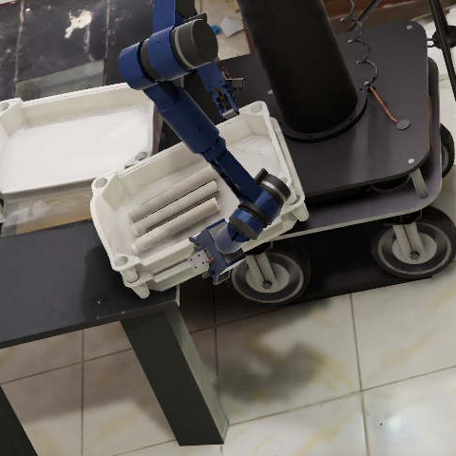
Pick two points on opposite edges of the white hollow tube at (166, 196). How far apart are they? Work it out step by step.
True span ~ 18.7 cm
Endpoints: (130, 217), (213, 170)
Apparent span = sqrt((213 - 130)**2 + (217 - 170)**2) = 95 px
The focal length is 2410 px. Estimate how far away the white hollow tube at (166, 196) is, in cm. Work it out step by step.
Distance from the camera = focal length * true span / apparent span = 2410 * 18.7 / 95 = 474.4 cm
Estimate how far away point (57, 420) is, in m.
5.11
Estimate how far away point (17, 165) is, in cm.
503.0
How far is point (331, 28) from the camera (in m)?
4.80
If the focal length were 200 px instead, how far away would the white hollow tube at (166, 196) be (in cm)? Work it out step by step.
Distance from the camera = focal length * true span / apparent span = 200 * 18.7 / 95 = 39.4 cm
